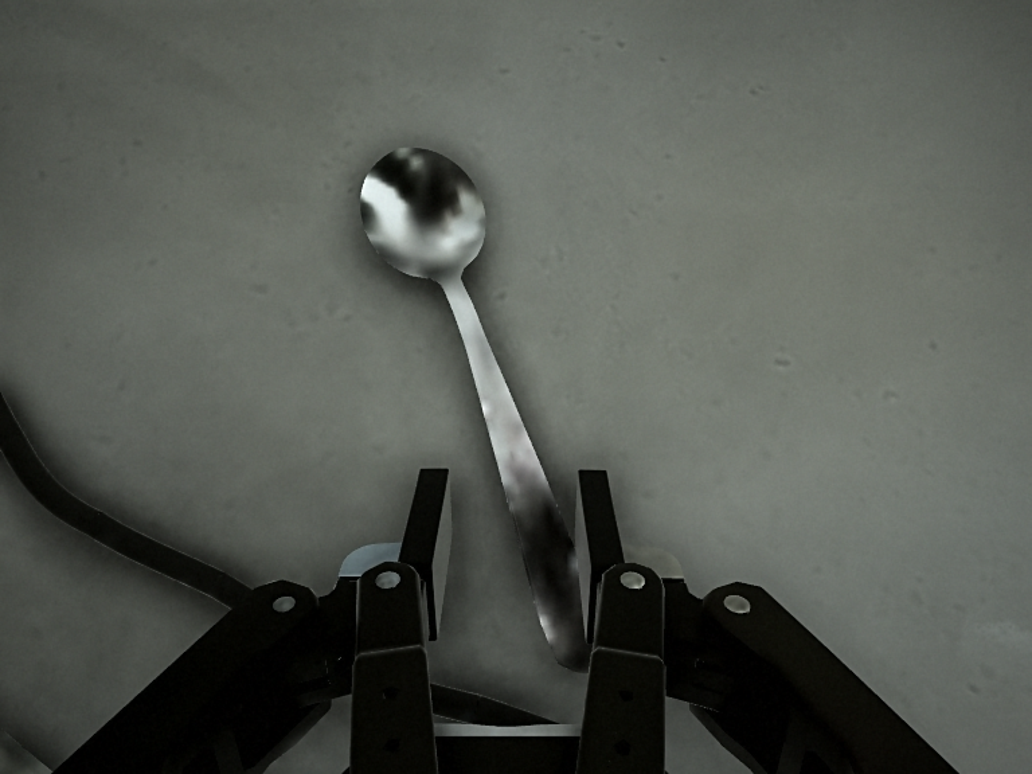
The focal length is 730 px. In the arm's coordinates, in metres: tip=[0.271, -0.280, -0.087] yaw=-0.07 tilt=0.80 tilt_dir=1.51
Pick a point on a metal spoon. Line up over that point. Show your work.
Metal spoon: pixel (413, 196)
Spot straight below the gripper: (512, 503)
Offset right in the image ≈ -0.031 m
Offset up in the image ≈ 0.096 m
Image right, in the arm's axes = (cos(yaw), sin(yaw)) = (cos(-0.07), sin(-0.07)) = (0.998, -0.070)
Image up, in the arm's axes = (-sin(yaw), cos(yaw)) = (0.070, 0.998)
Move = offset right × image right + offset up × image up = -0.031 × (0.998, -0.070) + 0.096 × (0.070, 0.998) = (-0.024, 0.098) m
Target = tip + move = (0.271, -0.280) + (-0.024, 0.098) = (0.247, -0.182) m
Distance to move = √((-0.024)² + 0.098²) = 0.101 m
Lined up to begin with (within 0.02 m)? 0.101 ≥ 0.02, so no
